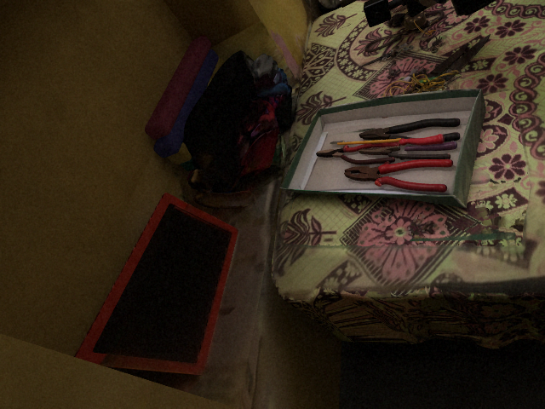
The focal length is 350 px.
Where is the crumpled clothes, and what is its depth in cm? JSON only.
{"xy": [279, 81], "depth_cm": 98.5}
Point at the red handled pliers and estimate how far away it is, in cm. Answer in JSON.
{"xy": [390, 168], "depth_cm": 68.0}
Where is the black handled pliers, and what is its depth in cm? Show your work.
Pixel: (401, 129)
Opposite edges: (363, 139), (459, 121)
Size in pixels = sqrt((459 - 363)^2 + (139 - 121)^2) = 98 px
Real size: about 19.1 cm
Distance from the camera = focal length * real size / size in pixels = 350 * 19.1 / 98 = 68.2 cm
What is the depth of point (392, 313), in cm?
63.2
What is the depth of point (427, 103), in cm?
72.2
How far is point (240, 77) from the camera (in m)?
0.916
